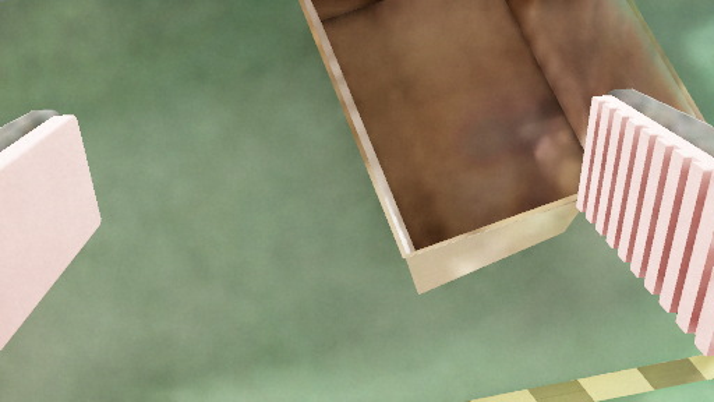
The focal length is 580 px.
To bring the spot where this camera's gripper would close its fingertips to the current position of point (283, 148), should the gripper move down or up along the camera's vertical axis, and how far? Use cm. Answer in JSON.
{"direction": "up", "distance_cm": 7.2}

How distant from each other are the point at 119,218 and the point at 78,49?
30.4cm

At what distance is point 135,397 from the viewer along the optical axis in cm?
94.6

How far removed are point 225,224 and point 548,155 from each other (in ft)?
1.708

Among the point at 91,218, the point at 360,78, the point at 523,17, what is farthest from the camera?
the point at 360,78

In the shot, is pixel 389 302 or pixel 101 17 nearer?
pixel 389 302

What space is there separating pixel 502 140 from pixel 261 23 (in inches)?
17.26

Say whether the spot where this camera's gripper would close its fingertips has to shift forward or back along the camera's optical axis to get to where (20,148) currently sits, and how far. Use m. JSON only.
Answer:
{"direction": "back", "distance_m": 0.032}

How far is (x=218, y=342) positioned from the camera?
0.936m

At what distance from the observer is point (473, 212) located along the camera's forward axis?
0.897 metres

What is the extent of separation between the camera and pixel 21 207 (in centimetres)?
7.5

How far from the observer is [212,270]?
94.7 centimetres

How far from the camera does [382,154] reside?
0.922 metres

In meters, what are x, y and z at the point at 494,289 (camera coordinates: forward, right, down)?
(0.889, 0.209, 0.135)

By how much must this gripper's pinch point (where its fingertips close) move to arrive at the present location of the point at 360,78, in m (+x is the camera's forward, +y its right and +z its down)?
(0.827, 0.009, -0.183)

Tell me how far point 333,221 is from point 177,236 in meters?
0.260

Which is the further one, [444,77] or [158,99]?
[158,99]

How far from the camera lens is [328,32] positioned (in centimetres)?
94.9

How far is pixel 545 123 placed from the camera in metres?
0.894

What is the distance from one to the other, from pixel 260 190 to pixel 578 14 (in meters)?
0.532

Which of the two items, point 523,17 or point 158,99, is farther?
point 158,99

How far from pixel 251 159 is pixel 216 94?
127 mm

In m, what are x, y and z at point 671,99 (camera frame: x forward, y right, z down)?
(0.568, 0.306, -0.098)

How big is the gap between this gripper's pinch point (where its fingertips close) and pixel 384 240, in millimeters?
812

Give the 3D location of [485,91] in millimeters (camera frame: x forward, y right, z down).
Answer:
(909, 201, -170)

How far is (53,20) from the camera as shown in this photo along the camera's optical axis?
1018 mm

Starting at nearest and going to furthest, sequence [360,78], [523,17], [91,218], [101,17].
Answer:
[91,218] → [523,17] → [360,78] → [101,17]
